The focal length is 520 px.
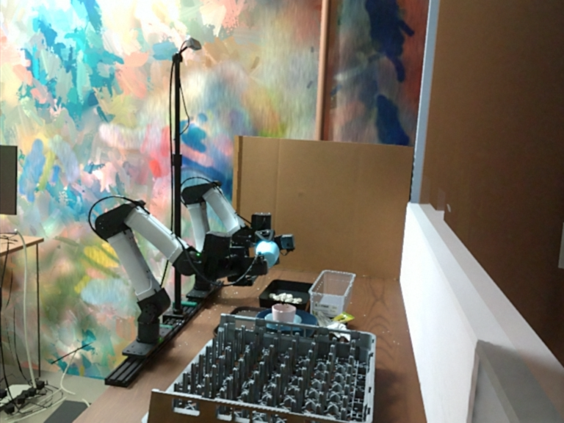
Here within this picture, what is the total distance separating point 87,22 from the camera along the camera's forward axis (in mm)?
2589

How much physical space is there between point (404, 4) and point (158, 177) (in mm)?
1410

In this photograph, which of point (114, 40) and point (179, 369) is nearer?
point (179, 369)

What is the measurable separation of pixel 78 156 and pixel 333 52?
1399 millimetres

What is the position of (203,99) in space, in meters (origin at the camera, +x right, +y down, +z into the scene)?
(-0.377, -0.539, 2.527)

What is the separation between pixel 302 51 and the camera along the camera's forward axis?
2.40m

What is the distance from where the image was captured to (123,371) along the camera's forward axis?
4.501ft

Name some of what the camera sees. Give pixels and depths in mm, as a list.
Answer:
- clear plastic bin (325, 297): 1839 mm
- grey dishwasher rack (358, 349): 1521 mm

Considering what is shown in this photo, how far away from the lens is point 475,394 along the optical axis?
2.666ft

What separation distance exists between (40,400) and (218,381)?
1764mm

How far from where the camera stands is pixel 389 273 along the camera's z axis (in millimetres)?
2426

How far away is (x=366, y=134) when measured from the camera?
239.5 cm

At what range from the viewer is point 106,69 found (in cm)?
260.5

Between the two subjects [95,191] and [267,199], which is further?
[95,191]

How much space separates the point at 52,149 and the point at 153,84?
2.175 feet

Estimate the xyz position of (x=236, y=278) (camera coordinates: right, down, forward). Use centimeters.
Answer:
(-13.2, 19.4, 151.4)

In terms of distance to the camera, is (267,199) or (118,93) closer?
(267,199)

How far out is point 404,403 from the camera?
1325 millimetres
